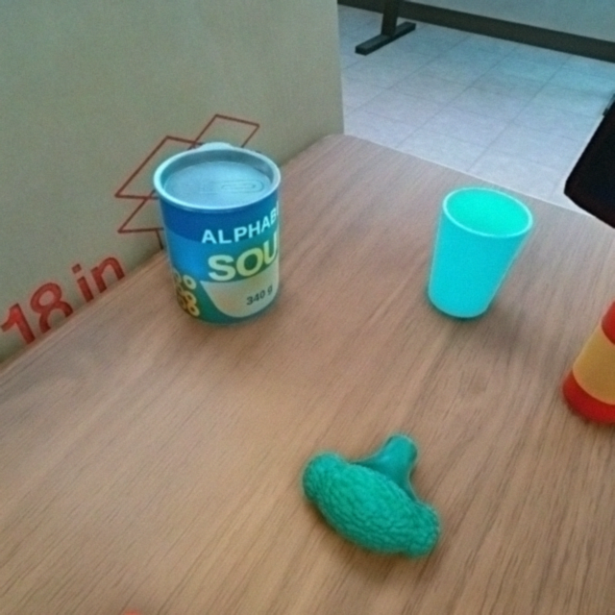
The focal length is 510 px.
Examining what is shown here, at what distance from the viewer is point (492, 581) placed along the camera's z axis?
203 millimetres

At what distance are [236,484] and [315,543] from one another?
0.043 m

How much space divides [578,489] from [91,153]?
0.307 m

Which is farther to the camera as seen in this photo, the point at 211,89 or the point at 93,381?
the point at 211,89

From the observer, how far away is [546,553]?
0.212 metres

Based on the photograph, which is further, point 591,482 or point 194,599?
point 591,482

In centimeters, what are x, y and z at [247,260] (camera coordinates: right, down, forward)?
(-3.2, -2.5, 27.3)

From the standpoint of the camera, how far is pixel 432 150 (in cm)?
200.8

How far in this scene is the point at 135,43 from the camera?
29.8cm

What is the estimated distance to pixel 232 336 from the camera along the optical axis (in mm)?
293

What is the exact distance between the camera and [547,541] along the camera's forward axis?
216 millimetres

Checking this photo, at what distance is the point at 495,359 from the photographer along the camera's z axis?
0.289 metres

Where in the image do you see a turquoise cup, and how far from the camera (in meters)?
[467, 252], 0.276 meters

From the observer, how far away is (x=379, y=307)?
1.035 feet

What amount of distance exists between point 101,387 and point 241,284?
0.090m

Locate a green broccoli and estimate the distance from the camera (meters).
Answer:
(390, 508), 0.194 meters

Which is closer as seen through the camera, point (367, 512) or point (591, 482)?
point (367, 512)

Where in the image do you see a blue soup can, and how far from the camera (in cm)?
[213, 284], 27.8 cm

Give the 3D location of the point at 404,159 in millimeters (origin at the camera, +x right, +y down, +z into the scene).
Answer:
(86, -132, 457)

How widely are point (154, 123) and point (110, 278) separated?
4.02 inches
